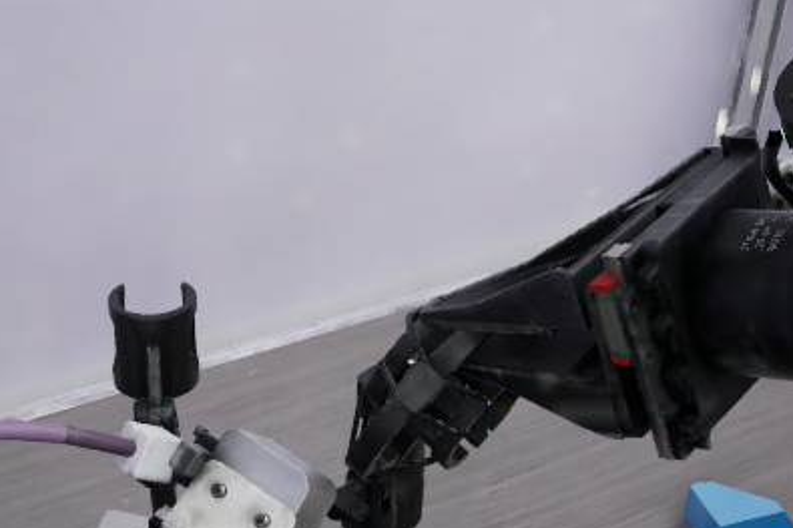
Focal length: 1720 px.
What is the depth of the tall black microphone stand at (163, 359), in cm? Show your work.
Physical span ≈ 4.0 cm
Endpoints: (112, 363), (198, 358)
Apparent span = sqrt((198 - 112)^2 + (363 - 358)^2) = 86 px
Depth = focal length * physical span / apparent span = 1720 * 4.0 / 86 = 80.0 cm
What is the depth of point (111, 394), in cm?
126.6
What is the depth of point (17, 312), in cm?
120.0
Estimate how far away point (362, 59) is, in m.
1.225
